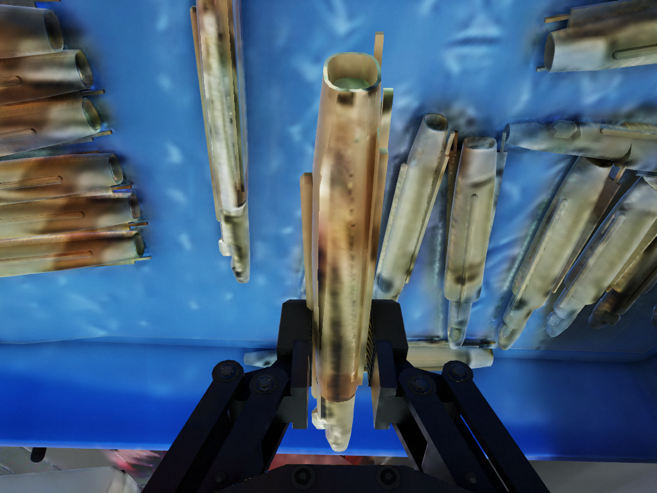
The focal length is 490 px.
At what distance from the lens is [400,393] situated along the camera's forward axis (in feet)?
0.382

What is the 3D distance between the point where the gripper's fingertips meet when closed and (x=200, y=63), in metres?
0.105

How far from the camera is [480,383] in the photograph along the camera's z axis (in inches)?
14.02

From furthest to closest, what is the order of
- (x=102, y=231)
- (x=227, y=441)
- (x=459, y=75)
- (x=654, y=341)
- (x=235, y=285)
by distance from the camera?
(x=654, y=341) → (x=235, y=285) → (x=102, y=231) → (x=459, y=75) → (x=227, y=441)

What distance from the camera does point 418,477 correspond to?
9.5 centimetres

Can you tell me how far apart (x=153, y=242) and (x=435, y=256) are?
0.158m

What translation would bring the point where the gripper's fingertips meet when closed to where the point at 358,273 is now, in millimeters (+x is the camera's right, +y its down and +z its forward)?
(3, -13, -35)

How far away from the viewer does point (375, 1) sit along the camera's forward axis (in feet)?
0.573

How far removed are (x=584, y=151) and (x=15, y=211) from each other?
26.2cm

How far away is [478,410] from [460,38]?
0.138 m

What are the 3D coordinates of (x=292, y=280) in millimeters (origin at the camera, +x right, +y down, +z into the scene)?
(-22, 20, 295)

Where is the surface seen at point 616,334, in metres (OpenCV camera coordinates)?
(0.201, 0.061, 0.343)

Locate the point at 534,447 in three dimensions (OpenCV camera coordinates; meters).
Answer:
(0.141, 0.137, 0.335)

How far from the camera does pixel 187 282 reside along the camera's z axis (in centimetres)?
29.5

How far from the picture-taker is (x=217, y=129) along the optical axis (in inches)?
7.52

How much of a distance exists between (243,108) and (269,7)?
0.122ft

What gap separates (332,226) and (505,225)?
7.31 inches

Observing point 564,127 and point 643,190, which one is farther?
point 643,190

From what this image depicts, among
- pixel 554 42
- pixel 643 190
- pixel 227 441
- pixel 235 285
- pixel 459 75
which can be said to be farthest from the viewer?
pixel 235 285

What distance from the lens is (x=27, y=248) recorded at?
10.00 inches

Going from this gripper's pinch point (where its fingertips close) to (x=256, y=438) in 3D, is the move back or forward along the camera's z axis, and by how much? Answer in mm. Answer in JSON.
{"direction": "back", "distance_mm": 41}

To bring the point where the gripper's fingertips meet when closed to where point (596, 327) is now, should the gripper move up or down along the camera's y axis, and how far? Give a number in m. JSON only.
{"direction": "down", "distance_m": 0.032}

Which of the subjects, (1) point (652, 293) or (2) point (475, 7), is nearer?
(2) point (475, 7)

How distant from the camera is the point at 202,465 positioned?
0.379 ft

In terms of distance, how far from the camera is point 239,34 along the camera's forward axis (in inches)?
6.75

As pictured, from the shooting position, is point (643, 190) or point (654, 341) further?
point (654, 341)

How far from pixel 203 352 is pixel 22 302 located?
11.9 centimetres
